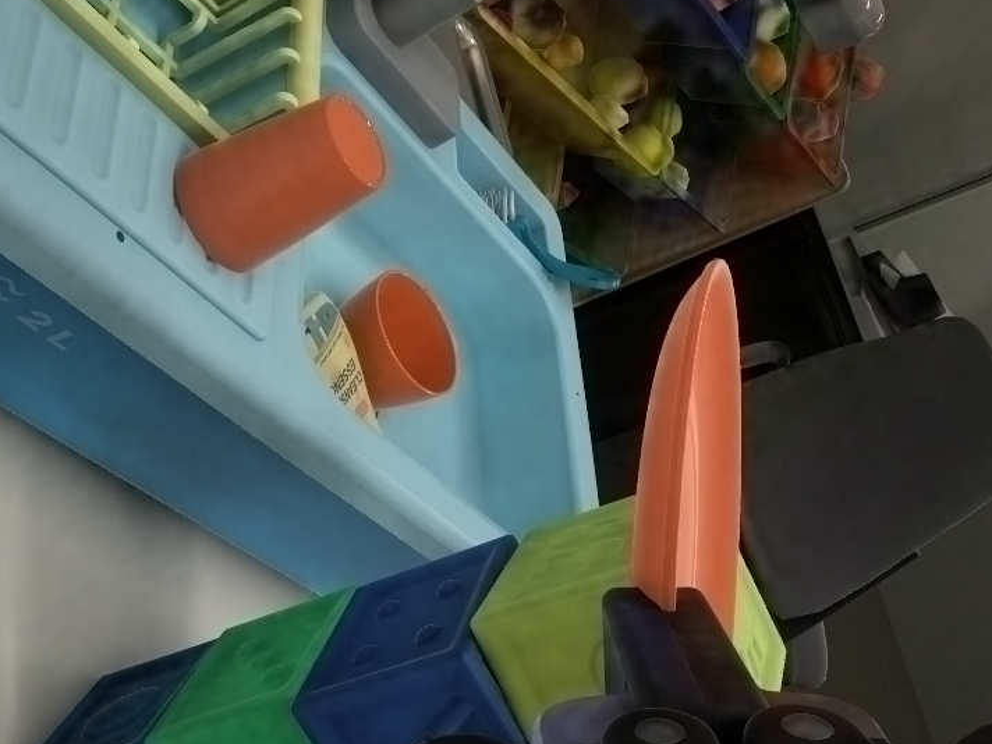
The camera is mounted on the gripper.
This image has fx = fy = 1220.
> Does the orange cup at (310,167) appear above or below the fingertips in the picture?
above
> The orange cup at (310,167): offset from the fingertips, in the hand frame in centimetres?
left 6.2 cm, up 5.5 cm, forward 19.4 cm
